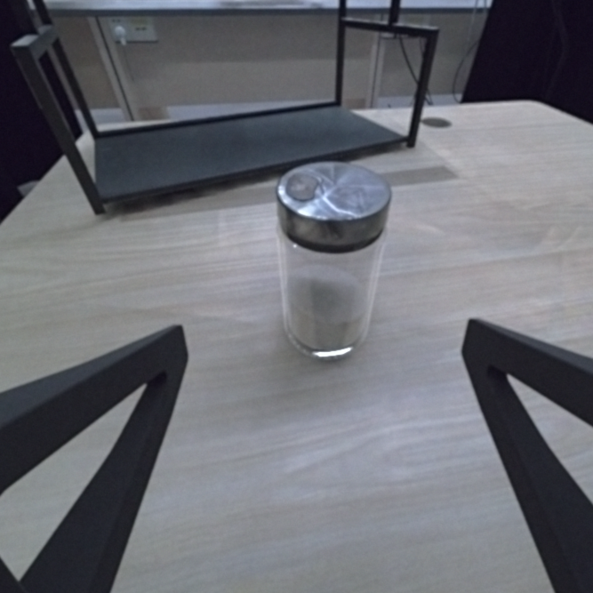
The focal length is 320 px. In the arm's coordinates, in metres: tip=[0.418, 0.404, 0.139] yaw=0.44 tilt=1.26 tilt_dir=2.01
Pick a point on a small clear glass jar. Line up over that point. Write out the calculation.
Small clear glass jar: at (339, 306)
Going straight down, the gripper lands at: (318, 445)
Gap right in the picture ≈ 0.010 m
Gap up in the picture ≈ 0.049 m
Picture right, in the arm's axes = (cos(yaw), sin(yaw)) = (cos(0.44), sin(0.44)) = (0.905, 0.426)
Picture up, in the arm's axes = (-sin(yaw), cos(yaw)) = (-0.426, 0.905)
Move = gap right × picture right + gap up × picture up = 0.010 × (0.905, 0.426) + 0.049 × (-0.426, 0.905) = (-0.012, 0.049) m
Goal = tip + move = (0.418, 0.404) + (-0.012, 0.049) = (0.406, 0.453) m
Distance to move = √((-0.012)² + 0.049²) = 0.050 m
Lined up already (within 0.02 m)? 0.050 ≥ 0.02, so no
